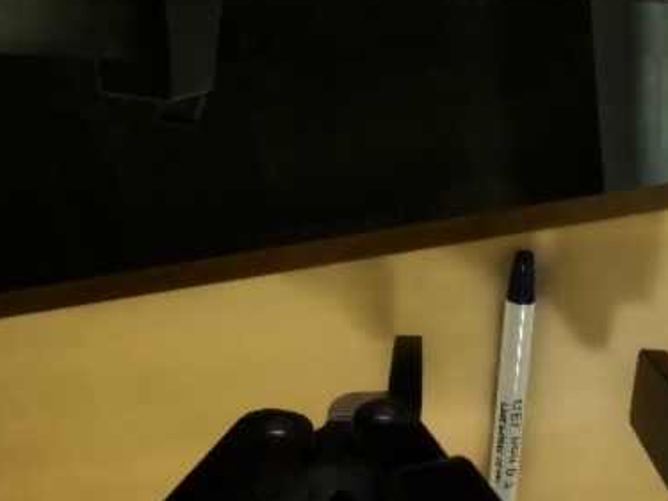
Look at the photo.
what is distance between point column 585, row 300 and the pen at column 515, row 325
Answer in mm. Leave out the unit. 23
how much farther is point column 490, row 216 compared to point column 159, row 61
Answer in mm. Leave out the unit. 30
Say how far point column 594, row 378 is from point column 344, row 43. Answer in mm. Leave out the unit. 772
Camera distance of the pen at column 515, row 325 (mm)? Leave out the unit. 172
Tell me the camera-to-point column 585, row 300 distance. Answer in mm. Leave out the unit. 175
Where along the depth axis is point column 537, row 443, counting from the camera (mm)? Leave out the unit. 189
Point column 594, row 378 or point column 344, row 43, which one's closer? point column 594, row 378
